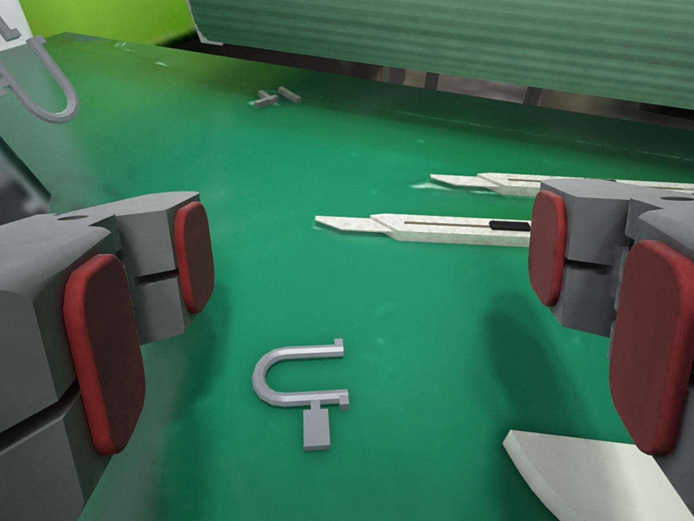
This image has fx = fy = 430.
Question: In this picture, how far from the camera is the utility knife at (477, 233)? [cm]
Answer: about 21.0 cm

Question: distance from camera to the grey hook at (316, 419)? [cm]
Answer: about 13.6 cm

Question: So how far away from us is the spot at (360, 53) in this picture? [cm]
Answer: about 29.5 cm

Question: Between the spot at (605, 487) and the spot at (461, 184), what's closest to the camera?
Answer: the spot at (605, 487)

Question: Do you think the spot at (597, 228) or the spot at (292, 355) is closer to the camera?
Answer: the spot at (597, 228)

